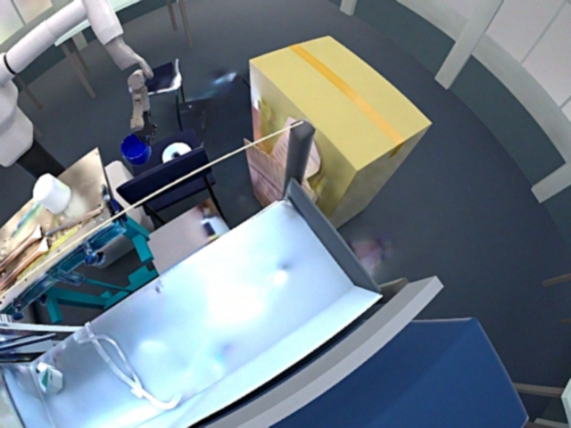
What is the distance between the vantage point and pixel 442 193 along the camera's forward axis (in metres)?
1.740

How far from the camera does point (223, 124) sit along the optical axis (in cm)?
183.5

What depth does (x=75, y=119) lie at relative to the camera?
1.831 meters

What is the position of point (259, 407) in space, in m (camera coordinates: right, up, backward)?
(-0.050, -0.369, -0.411)

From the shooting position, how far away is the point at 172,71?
1.374 meters

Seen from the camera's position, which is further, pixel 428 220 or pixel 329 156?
pixel 428 220

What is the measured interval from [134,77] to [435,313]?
6.404 ft

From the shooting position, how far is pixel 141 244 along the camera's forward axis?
0.894 metres

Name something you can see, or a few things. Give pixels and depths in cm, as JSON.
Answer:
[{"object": "loose white strip", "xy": [142, 392], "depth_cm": 62.9}, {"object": "blue round container", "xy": [138, 157], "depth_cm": 85.9}, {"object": "long brown strip", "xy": [3, 263], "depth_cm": 53.8}, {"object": "white cylinder", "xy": [50, 195], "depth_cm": 56.9}]

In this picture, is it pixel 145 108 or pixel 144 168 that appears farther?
pixel 144 168

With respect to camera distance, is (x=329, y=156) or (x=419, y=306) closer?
(x=419, y=306)

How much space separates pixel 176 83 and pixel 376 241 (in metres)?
1.529

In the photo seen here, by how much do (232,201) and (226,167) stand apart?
253 mm

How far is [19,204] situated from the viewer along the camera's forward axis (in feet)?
4.893

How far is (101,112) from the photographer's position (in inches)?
73.11

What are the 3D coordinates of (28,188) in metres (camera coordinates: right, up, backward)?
(-2.283, 0.226, -1.551)

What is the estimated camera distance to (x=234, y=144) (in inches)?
69.87

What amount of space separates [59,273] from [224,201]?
1099 millimetres
